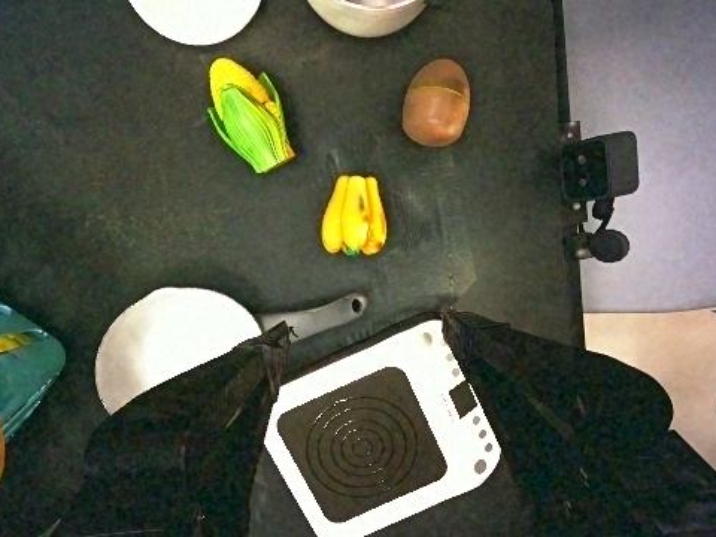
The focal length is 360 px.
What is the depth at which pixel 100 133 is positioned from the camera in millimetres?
278

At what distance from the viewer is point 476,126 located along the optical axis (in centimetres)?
28.9

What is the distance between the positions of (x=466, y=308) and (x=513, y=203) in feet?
0.321

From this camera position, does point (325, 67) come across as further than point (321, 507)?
No

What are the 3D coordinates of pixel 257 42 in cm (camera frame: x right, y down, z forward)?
(-7.5, -17.1, 27.3)

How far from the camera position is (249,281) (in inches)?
11.87

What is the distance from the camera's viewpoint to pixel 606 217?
0.278m

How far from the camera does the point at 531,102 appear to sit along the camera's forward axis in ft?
0.944

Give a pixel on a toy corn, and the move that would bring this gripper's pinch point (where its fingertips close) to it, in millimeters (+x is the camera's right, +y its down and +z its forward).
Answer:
(261,126), offset (-69, -121, 104)

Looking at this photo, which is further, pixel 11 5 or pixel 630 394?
pixel 11 5

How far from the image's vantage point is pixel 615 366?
81mm

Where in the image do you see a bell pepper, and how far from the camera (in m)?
[354,205], 0.254 m

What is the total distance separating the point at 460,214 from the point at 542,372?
9.10 inches

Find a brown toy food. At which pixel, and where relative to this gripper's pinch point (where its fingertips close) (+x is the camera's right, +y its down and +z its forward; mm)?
(430, 124), offset (46, -124, 107)

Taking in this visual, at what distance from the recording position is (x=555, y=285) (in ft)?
1.027

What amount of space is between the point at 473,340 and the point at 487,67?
253 mm

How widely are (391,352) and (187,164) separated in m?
0.218

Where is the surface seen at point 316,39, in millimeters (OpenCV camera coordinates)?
(-30, -175, 274)

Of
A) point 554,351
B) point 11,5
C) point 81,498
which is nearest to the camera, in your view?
point 81,498

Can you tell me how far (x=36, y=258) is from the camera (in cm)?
29.1
